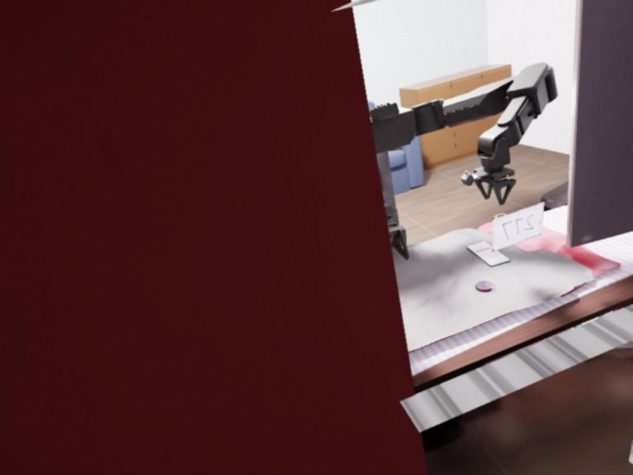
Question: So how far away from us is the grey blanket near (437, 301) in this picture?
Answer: 1256 mm

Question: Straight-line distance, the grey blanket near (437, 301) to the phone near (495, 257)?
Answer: 304 mm

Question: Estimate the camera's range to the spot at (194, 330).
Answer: 780 mm

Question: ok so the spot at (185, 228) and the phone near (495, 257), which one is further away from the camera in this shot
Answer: The phone near (495, 257)

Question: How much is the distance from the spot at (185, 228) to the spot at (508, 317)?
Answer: 931 mm

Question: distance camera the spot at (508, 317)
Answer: 1157 mm

